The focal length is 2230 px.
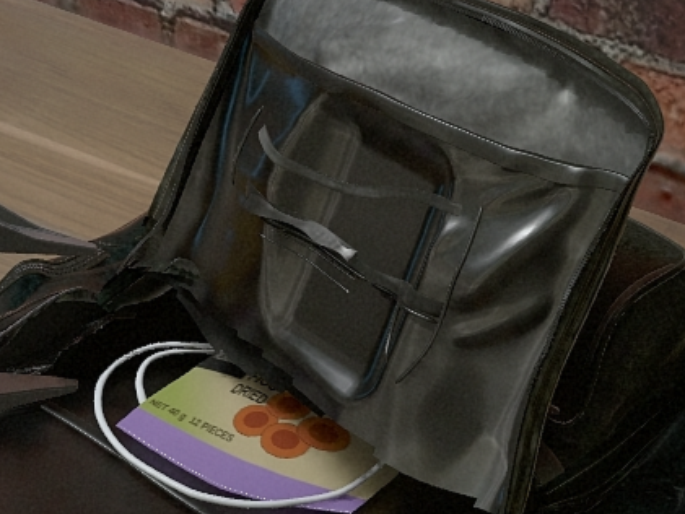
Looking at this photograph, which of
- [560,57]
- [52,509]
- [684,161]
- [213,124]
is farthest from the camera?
[684,161]

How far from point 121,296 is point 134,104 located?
0.40m

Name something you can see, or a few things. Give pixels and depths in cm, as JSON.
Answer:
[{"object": "white cable", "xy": [111, 439], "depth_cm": 118.5}]

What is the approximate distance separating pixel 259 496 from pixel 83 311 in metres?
0.22

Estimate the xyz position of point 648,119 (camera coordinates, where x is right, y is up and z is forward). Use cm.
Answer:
(14.3, 6.4, 104.3)

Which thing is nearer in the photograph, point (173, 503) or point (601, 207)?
point (601, 207)

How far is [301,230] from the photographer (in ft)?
3.77

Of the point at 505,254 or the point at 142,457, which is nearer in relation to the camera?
the point at 505,254

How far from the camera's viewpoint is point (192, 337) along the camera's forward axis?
1303mm

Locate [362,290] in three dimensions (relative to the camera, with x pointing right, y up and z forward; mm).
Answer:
(10, -17, 1128)

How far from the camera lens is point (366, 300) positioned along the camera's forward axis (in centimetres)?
112.6

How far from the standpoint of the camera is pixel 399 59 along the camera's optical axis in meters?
1.12

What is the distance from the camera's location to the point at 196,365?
127.6cm

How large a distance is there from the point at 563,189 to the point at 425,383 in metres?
0.12

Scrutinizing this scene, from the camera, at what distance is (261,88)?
1180mm

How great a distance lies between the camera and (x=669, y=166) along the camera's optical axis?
1.54 metres

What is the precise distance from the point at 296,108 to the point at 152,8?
58.2 cm

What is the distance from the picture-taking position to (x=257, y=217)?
1.16 metres
